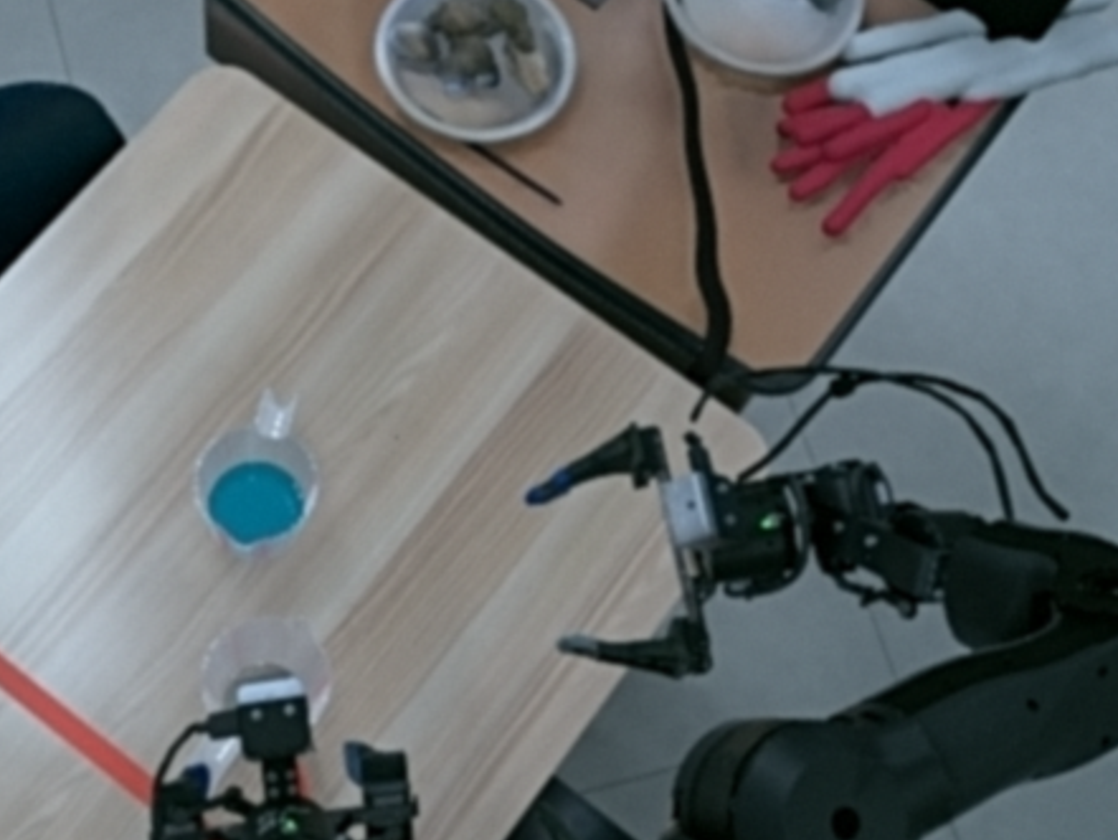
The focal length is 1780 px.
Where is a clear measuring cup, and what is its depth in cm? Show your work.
Location: (282, 475)
Endpoints: (212, 530), (303, 444)
Apparent size = sqrt((303 - 212)**2 + (530 - 444)**2) = 125 px
True size ~ 9.7 cm
Distance from the camera = focal length * true size / apparent size = 1780 * 9.7 / 125 = 138.1 cm
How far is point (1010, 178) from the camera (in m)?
2.447
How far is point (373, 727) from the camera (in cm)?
136.8
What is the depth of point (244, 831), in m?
1.065
